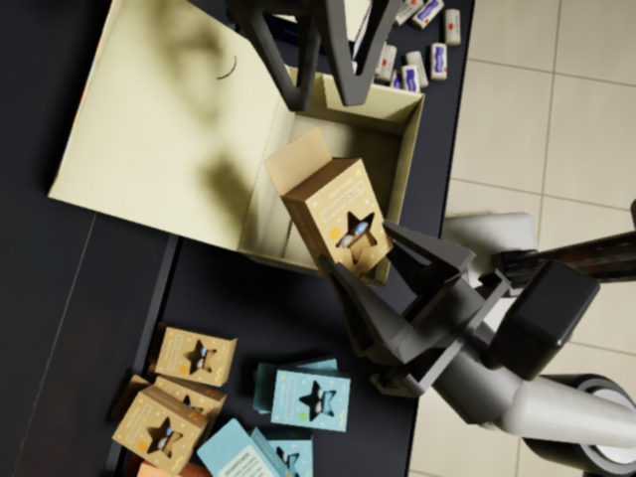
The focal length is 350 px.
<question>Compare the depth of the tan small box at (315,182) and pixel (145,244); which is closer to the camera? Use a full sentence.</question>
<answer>Out of the tan small box at (315,182) and pixel (145,244), closest to the camera is the tan small box at (315,182).</answer>
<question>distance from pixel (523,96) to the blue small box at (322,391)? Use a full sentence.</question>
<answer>The 3D distance between pixel (523,96) and the blue small box at (322,391) comes to 176 centimetres.</answer>
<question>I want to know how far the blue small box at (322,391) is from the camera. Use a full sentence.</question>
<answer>In camera coordinates, the blue small box at (322,391) has a depth of 36 centimetres.</answer>
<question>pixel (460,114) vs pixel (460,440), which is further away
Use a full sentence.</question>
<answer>Comparing pixel (460,114) with pixel (460,440), the object at greater depth is pixel (460,114).</answer>
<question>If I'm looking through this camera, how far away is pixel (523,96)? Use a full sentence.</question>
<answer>The scene depth at pixel (523,96) is 162 centimetres.</answer>
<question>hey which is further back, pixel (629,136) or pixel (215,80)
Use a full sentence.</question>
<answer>In this photo, of pixel (629,136) and pixel (215,80), the more distant one is pixel (629,136).</answer>
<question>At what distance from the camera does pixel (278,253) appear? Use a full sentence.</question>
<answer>The camera is separated from pixel (278,253) by 45 centimetres.</answer>
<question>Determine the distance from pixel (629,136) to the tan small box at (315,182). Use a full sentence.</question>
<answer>Going straight from pixel (629,136) to the tan small box at (315,182) covers 198 centimetres.</answer>
